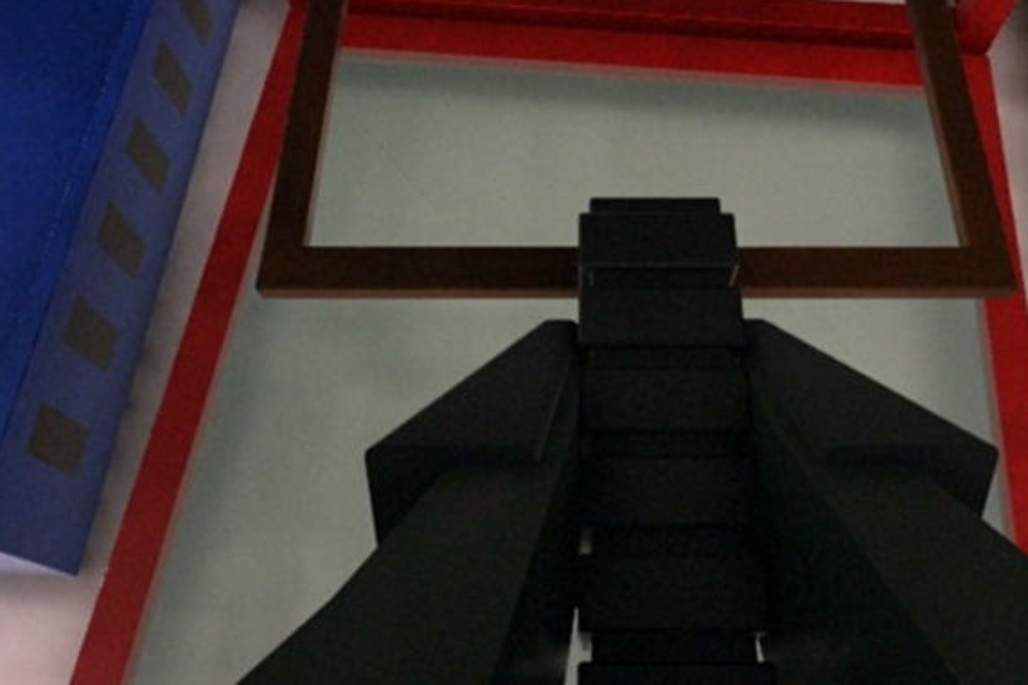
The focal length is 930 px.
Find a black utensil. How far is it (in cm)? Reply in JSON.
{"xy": [689, 556], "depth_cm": 6.9}
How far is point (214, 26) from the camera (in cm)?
22.0
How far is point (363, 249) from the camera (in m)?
0.114
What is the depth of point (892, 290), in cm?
11.1
